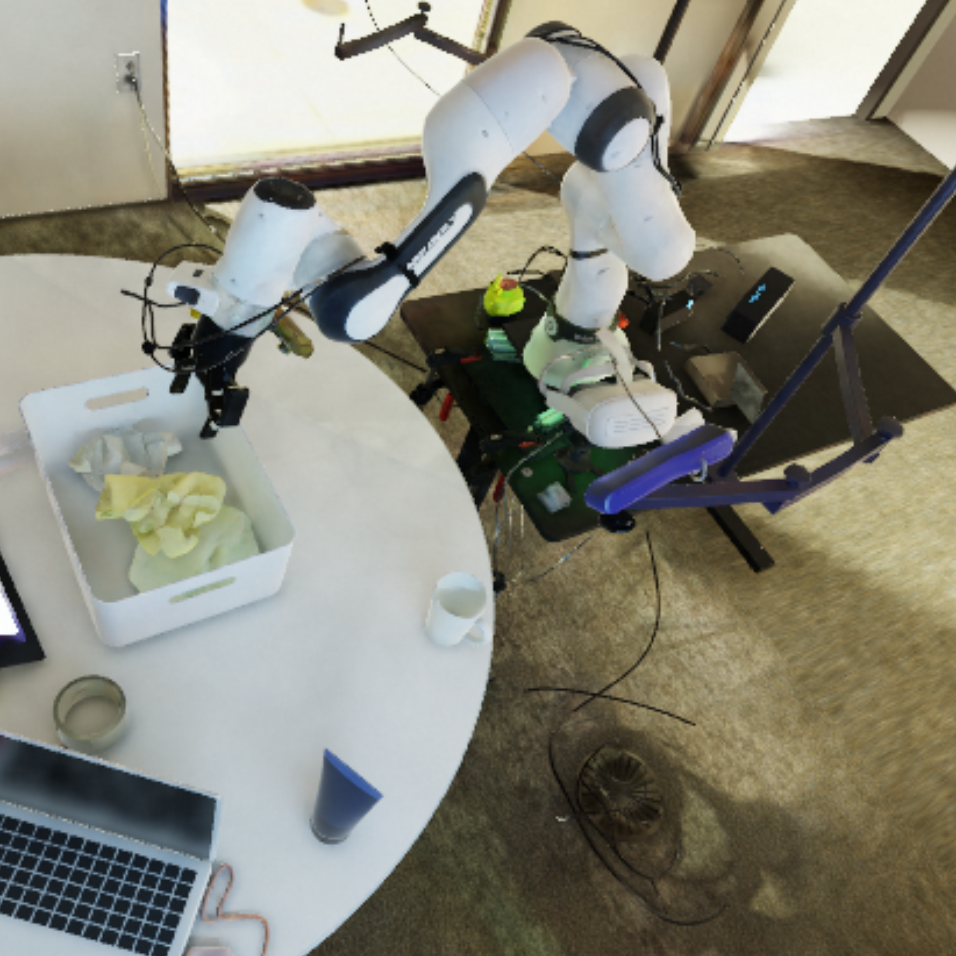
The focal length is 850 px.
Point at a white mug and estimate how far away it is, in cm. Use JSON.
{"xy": [445, 617], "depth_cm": 125.6}
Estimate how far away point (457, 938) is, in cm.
177.2
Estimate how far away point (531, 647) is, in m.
2.209
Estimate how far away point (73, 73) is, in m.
2.480
